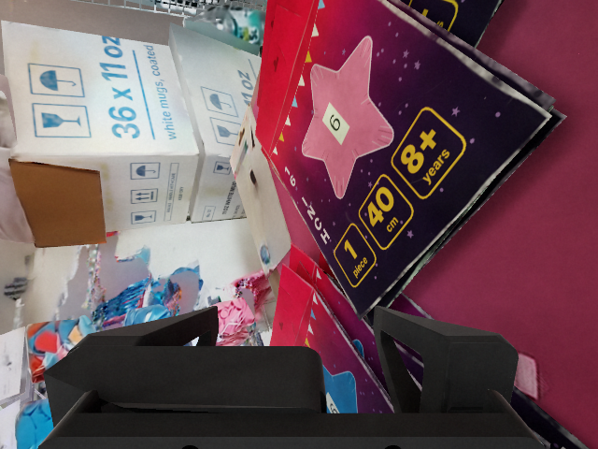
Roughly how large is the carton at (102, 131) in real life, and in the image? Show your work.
Physical size ≈ 42.9 cm
Edge pixels: (97, 34), (108, 231)
Size in pixels = √((108 − 97)² + (231 − 34)²) = 197 px
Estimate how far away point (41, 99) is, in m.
0.592
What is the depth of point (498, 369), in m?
0.094
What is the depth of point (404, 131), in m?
0.188
